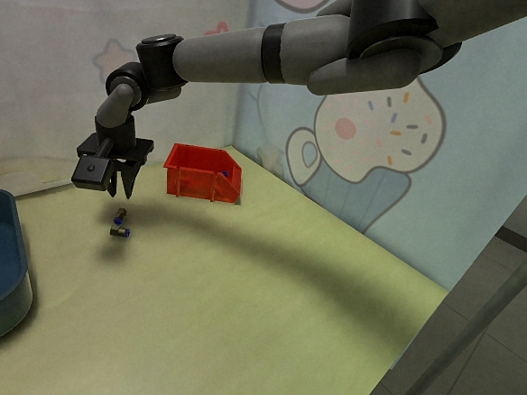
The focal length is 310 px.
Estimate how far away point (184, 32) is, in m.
0.63
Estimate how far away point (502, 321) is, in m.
1.41
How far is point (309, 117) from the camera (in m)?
0.68
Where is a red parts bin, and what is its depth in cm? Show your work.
Pixel: (194, 167)
Endpoints: (166, 168), (240, 178)
Size in pixels = √((240 - 166)² + (178 - 168)²) = 75 px
Actual size ≈ 16.3 cm
Depth = focal length · actual size / size in pixels = 310 · 16.3 / 75 = 67.4 cm
